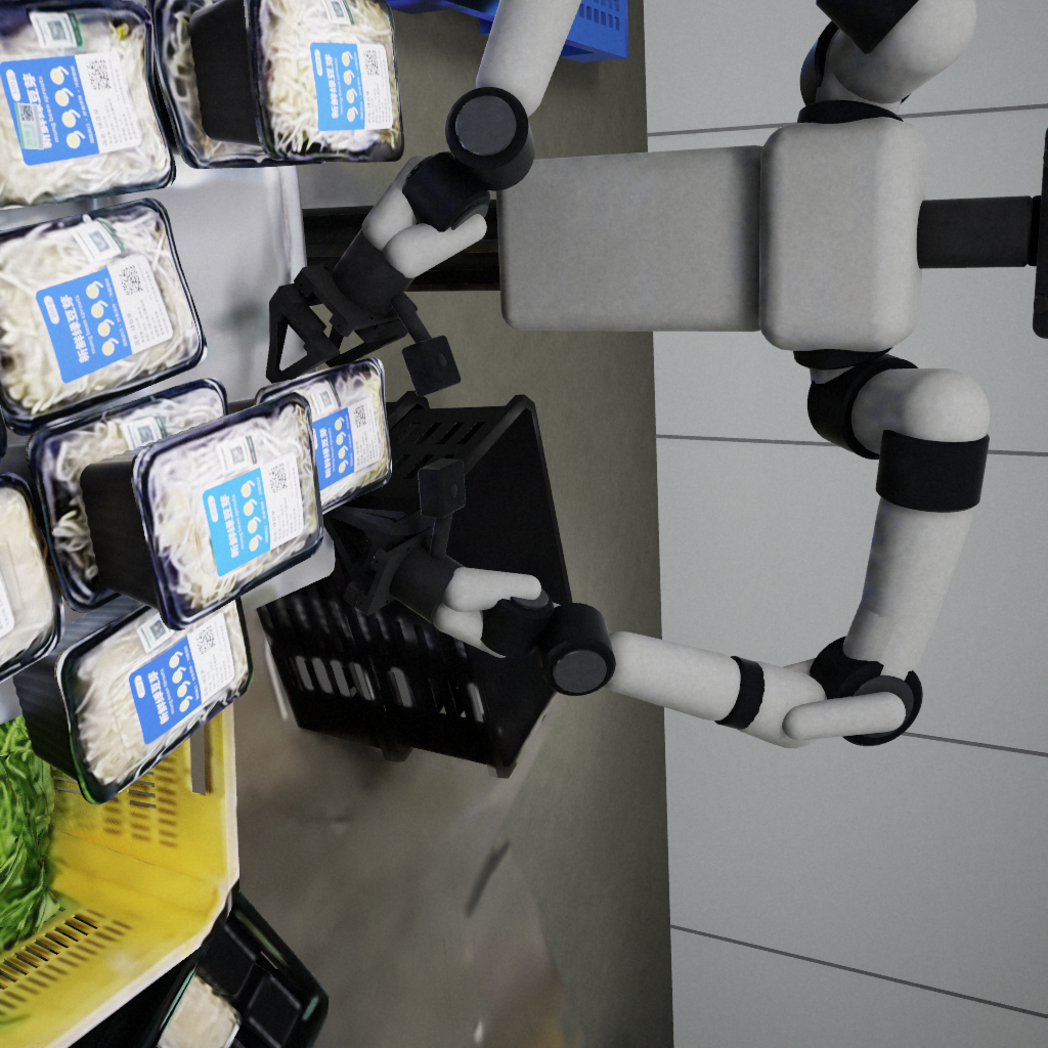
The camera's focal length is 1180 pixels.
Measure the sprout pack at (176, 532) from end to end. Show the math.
True size ~ 17.4 cm
Opposite edges: (95, 562), (319, 480)
Apparent size = sqrt((319 - 95)**2 + (562 - 480)**2) = 239 px
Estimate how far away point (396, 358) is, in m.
2.594
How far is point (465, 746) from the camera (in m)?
2.181
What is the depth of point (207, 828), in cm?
134.6
